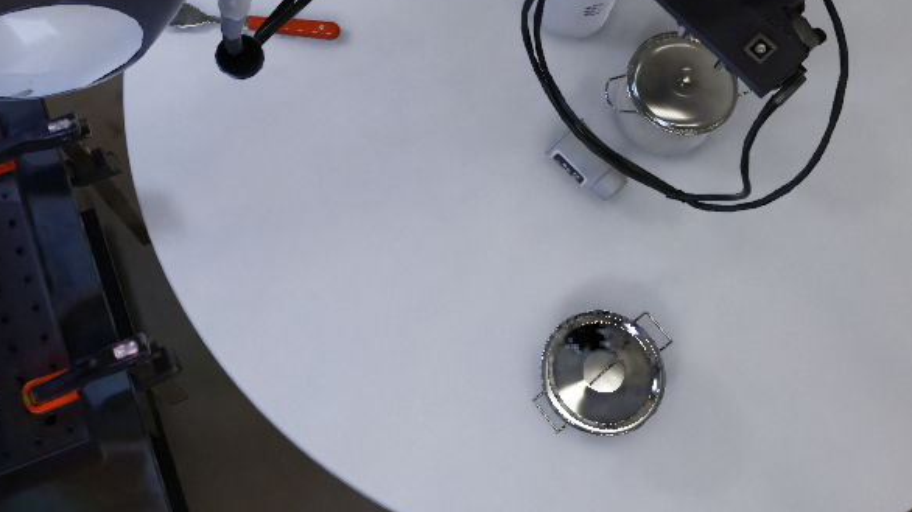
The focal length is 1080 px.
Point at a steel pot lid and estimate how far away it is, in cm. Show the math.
Position in the image: (612, 399)
Opposite edges: (540, 372), (666, 372)
Span in pixels = 666 - 540 = 126 px
True span ≈ 10.1 cm
Depth = focal length · true span / span in pixels = 1080 · 10.1 / 126 = 86.6 cm
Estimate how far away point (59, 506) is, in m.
0.826
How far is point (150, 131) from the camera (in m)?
0.990
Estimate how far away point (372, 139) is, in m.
0.989
